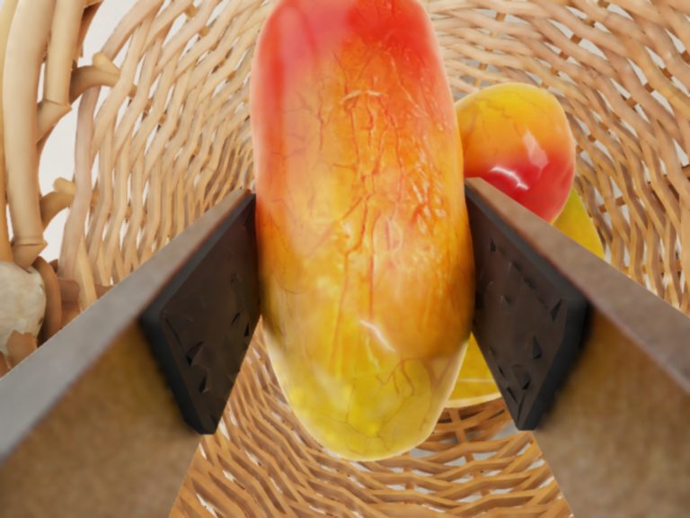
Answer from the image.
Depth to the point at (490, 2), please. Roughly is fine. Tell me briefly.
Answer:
The point at (490, 2) appears at a camera distance of 11 centimeters.
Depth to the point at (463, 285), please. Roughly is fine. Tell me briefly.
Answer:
The point at (463, 285) appears at a camera distance of 5 centimeters.
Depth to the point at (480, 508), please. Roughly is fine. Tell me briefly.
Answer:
The point at (480, 508) appears at a camera distance of 11 centimeters.
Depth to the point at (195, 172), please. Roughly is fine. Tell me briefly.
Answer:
The point at (195, 172) appears at a camera distance of 11 centimeters.
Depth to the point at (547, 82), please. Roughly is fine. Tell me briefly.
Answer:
The point at (547, 82) appears at a camera distance of 13 centimeters.
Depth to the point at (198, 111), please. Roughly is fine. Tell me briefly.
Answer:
The point at (198, 111) appears at a camera distance of 10 centimeters.
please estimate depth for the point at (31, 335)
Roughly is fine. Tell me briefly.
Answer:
The distance from the camera to the point at (31, 335) is 5 centimeters.
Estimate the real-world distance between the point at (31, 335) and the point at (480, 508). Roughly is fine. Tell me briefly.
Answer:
The estimated distance from the point at (480, 508) to the point at (31, 335) is 14 centimeters.
